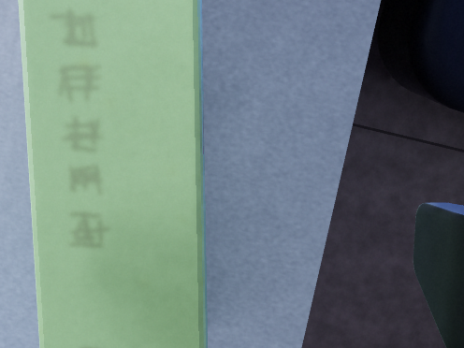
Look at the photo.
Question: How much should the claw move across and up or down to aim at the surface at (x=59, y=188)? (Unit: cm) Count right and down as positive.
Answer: -2.0, -0.3

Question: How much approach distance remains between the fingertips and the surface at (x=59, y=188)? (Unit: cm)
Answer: 1.8

